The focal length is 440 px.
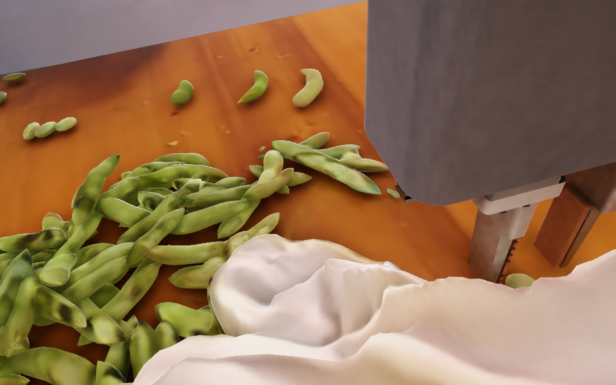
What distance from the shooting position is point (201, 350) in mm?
134

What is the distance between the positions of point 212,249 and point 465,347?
141 millimetres

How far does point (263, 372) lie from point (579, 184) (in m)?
0.143

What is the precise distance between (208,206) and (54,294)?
8.1 cm

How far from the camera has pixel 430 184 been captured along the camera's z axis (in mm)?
112

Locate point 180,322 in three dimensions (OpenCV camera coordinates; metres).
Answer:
(-0.054, 0.055, 0.187)

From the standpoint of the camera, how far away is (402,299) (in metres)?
0.117

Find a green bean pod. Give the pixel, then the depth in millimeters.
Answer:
(317, 81), 327 millimeters

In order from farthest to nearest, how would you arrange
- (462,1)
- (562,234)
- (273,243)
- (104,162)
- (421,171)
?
1. (104,162)
2. (273,243)
3. (562,234)
4. (421,171)
5. (462,1)

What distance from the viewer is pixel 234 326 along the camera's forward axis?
16.4 cm

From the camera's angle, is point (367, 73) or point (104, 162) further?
point (104, 162)

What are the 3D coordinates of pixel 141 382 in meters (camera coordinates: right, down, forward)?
(-0.046, 0.053, 0.122)

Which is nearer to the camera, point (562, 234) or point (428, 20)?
point (428, 20)

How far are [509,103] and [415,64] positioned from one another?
0.023m

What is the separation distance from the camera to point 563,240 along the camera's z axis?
0.183 m

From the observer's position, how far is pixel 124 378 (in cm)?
17.2

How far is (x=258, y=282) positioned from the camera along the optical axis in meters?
0.193

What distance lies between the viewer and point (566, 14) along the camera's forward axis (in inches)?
3.38
